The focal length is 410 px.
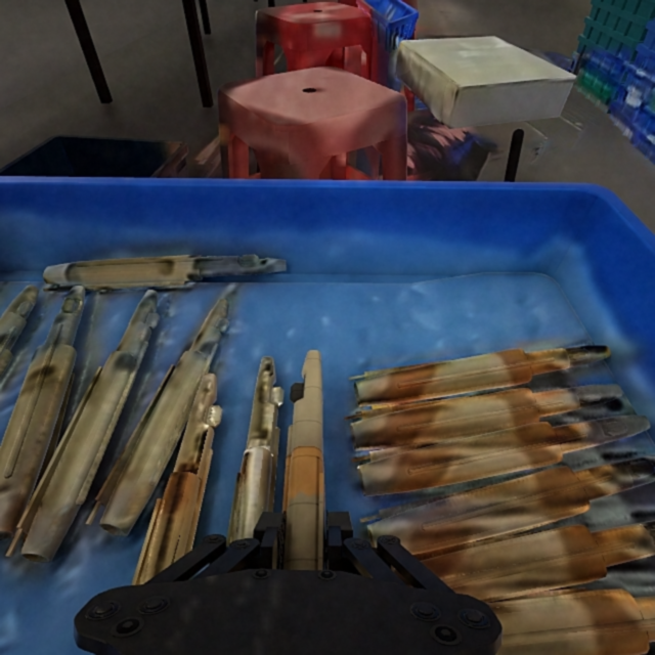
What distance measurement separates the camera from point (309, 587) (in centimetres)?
9.9

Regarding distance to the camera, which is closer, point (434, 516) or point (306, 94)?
point (434, 516)

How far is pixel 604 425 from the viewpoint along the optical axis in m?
0.21

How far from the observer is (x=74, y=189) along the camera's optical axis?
0.944ft

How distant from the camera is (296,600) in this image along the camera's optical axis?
0.09m

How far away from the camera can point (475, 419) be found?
21.4cm

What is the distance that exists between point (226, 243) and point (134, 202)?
68mm

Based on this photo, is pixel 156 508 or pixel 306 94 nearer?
pixel 156 508

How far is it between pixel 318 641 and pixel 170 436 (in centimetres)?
15.2

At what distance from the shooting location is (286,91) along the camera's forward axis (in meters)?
0.74

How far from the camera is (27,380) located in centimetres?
22.5

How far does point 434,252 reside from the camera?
0.31m

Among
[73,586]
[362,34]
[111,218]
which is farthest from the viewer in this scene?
[362,34]

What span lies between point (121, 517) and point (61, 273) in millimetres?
196

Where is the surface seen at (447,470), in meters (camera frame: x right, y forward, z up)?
(0.056, 0.195, -0.067)

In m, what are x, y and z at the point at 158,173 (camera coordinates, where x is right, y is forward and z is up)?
(-0.413, 1.009, 0.375)

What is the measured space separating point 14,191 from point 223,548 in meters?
0.29
